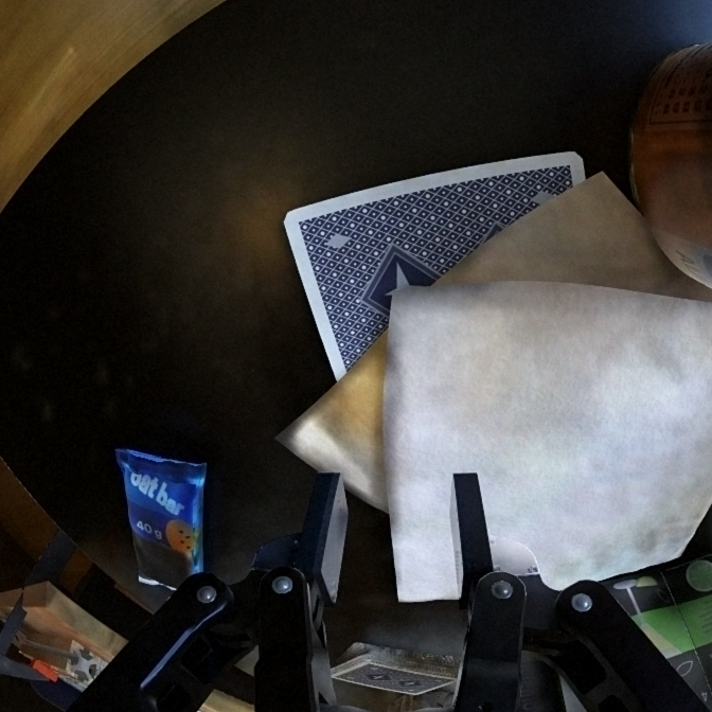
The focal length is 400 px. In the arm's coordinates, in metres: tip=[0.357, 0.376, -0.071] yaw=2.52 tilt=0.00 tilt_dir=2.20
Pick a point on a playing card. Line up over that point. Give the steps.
Playing card: pixel (358, 227)
Going straight down, the gripper lands at: (399, 459)
Error right in the image ≈ -0.010 m
Error up in the image ≈ 0.080 m
Image right, in the arm's axes = (cos(yaw), sin(yaw)) = (cos(2.52), sin(2.52)) = (-0.813, 0.582)
Image up, in the arm's axes = (-sin(yaw), cos(yaw)) = (-0.582, -0.813)
Move = error right × image right + error up × image up = -0.010 × (-0.813, 0.582) + 0.080 × (-0.582, -0.813) = (-0.038, -0.071) m
New position = tip + move = (0.357, 0.376) + (-0.038, -0.071) = (0.319, 0.305) m
Length of the move = √((-0.038)² + (-0.071)²) = 0.081 m
Lined up to begin with (within 0.02 m)? 0.081 ≥ 0.02, so no
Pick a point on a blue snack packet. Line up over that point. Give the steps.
Blue snack packet: pixel (171, 524)
Going straight down, the gripper lands at: (399, 459)
Error right in the image ≈ -0.107 m
Error up in the image ≈ -0.042 m
Image right, in the arm's axes = (cos(yaw), sin(yaw)) = (cos(2.52), sin(2.52)) = (-0.813, 0.582)
Image up, in the arm's axes = (-sin(yaw), cos(yaw)) = (-0.582, -0.813)
Move = error right × image right + error up × image up = -0.107 × (-0.813, 0.582) + (-0.042) × (-0.582, -0.813) = (0.111, -0.028) m
New position = tip + move = (0.357, 0.376) + (0.111, -0.028) = (0.468, 0.348) m
Length of the move = √(0.111² + (-0.028)²) = 0.114 m
Lined up to begin with (within 0.02 m)? 0.114 ≥ 0.02, so no
